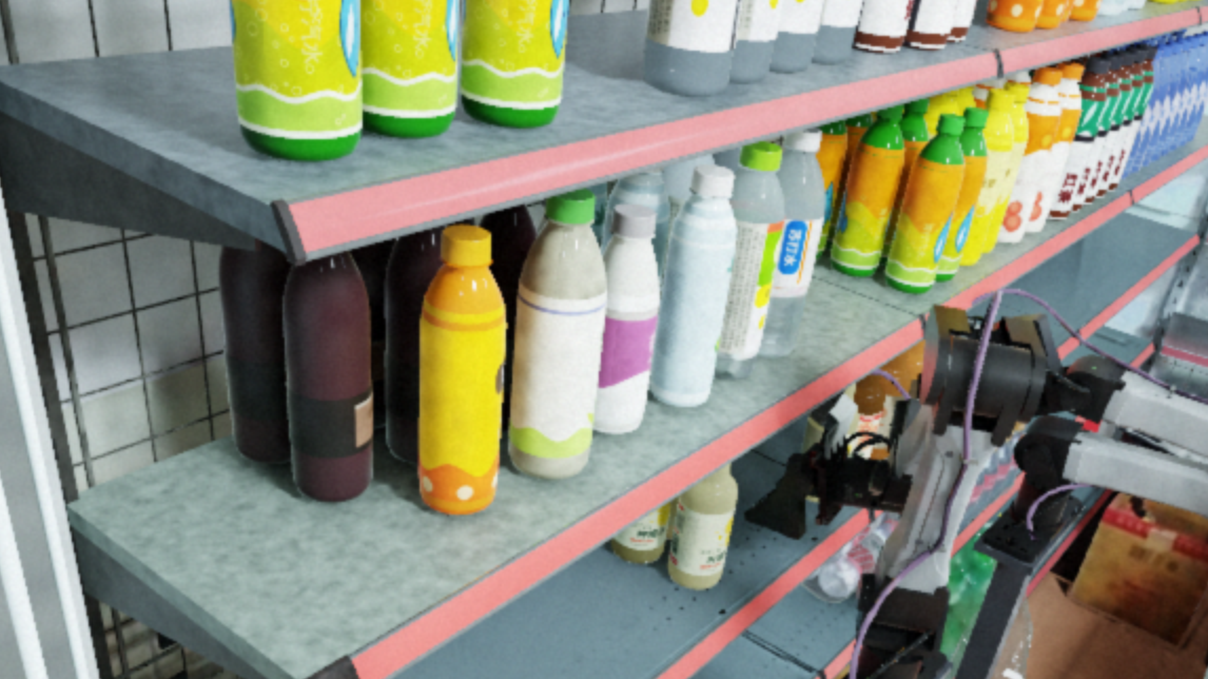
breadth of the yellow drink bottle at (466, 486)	6 cm.
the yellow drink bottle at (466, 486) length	22 cm.
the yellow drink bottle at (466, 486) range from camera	83 cm.
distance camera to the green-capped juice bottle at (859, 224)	136 cm.
